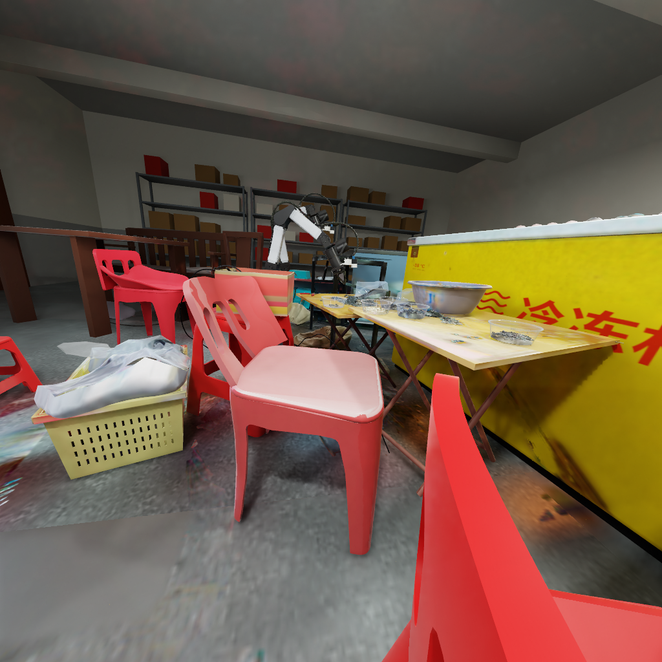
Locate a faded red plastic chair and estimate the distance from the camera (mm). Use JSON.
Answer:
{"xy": [272, 394], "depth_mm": 600}

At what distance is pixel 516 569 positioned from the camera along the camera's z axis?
66mm

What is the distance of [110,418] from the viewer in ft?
2.44

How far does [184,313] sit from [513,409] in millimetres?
2691

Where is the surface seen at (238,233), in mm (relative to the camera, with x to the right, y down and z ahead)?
(-981, -1037, 2610)

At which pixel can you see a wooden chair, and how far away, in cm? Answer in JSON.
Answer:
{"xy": [245, 239], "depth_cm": 263.1}

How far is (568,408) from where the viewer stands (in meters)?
0.81

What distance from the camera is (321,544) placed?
25.00 inches

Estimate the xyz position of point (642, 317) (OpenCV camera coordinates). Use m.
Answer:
(0.838, -0.036, 0.659)

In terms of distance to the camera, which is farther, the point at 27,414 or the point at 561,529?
the point at 27,414

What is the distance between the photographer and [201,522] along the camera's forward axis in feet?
2.18

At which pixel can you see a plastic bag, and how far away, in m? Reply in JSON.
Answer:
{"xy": [105, 387], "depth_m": 0.672}

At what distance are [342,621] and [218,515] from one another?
0.39 metres

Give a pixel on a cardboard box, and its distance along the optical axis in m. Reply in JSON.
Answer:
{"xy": [279, 285], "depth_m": 0.990}

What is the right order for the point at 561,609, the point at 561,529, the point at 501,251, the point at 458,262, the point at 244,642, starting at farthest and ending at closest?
the point at 458,262 > the point at 501,251 > the point at 561,529 > the point at 244,642 > the point at 561,609

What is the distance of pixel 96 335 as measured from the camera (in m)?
1.87

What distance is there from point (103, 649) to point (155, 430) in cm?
48.1

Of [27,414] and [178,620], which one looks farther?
[27,414]

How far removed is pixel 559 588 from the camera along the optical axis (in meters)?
0.58

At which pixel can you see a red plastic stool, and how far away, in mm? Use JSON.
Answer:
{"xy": [213, 384], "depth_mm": 1025}

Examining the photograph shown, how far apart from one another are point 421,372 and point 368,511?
1.00 meters

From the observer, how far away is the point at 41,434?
36.00 inches

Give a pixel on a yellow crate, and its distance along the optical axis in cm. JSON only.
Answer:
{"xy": [133, 425], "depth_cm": 78.2}
